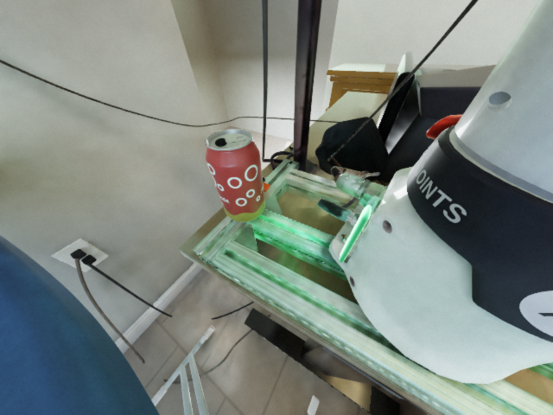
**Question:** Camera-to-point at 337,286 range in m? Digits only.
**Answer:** 0.218

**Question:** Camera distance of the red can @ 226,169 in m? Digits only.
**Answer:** 0.175

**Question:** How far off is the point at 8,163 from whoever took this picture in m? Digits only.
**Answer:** 0.368

